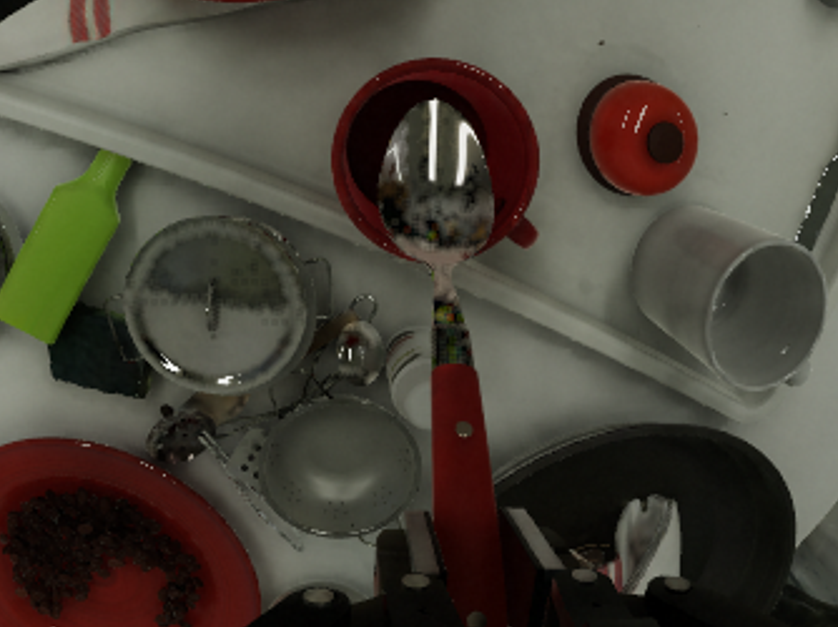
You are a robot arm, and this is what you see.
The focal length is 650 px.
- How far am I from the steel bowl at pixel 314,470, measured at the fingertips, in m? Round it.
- Roughly 0.26m.
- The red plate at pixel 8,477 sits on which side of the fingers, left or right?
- Left.
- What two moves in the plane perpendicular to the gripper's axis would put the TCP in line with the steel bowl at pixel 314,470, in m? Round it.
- Left by 0.05m and down by 0.06m.
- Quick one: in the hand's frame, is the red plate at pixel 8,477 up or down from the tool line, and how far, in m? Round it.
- Down by 0.07m.
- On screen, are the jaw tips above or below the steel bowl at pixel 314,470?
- Below.
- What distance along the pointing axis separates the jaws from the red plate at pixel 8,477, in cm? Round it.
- Roughly 24cm.
